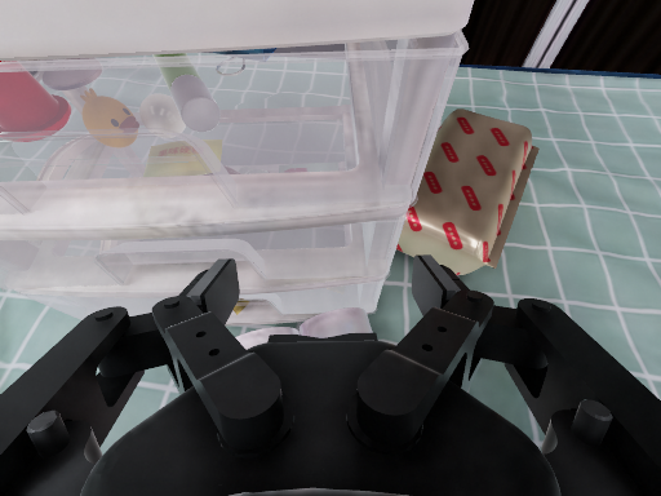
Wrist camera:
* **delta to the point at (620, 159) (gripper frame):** Right: 300 millimeters, then up: 40 millimeters, then forward: 177 millimeters.
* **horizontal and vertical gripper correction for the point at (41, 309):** Left: 219 millimeters, then down: 62 millimeters.
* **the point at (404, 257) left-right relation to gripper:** Right.
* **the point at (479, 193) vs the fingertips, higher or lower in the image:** Higher.
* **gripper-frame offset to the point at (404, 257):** Right: 66 millimeters, then down: 33 millimeters, then forward: 92 millimeters.
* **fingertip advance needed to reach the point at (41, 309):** 62 millimeters.
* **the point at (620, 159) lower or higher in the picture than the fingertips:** Higher.
